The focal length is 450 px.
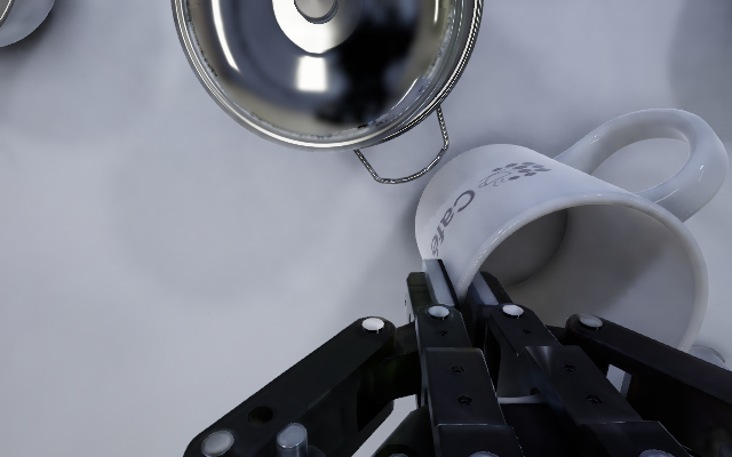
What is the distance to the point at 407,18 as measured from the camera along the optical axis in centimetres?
13.8

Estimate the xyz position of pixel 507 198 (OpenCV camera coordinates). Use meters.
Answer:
(0.046, -0.010, 0.146)

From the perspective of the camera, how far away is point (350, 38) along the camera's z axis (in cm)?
13.8

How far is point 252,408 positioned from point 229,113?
101mm

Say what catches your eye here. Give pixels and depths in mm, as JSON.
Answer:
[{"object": "silver pot", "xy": [474, 14], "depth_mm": 146}]

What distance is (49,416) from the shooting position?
28.5cm

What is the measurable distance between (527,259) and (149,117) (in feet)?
0.674

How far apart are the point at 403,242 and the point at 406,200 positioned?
0.96 inches

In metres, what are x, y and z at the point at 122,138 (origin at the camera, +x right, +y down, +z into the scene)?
(-0.122, -0.045, 0.226)

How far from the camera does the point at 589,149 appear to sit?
0.669 feet

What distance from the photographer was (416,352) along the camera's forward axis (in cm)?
11.4

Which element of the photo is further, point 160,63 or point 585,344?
point 160,63

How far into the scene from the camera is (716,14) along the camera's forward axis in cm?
21.1

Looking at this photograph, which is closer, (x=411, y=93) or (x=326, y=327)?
(x=411, y=93)

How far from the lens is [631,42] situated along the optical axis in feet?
0.704

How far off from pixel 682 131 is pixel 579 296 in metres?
0.080

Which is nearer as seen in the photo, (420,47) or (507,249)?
(420,47)

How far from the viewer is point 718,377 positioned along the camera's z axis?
0.095 metres
